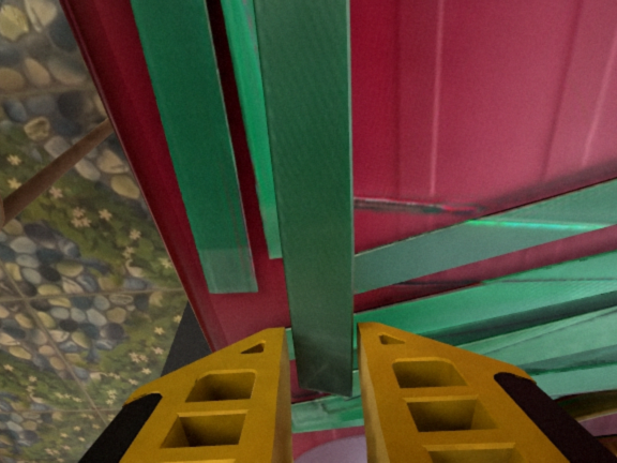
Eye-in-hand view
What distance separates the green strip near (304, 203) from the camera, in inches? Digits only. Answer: 2.9
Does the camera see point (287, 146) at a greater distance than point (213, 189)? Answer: no
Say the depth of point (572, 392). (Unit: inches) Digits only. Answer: 5.9
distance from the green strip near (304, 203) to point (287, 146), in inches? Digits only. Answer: 0.4
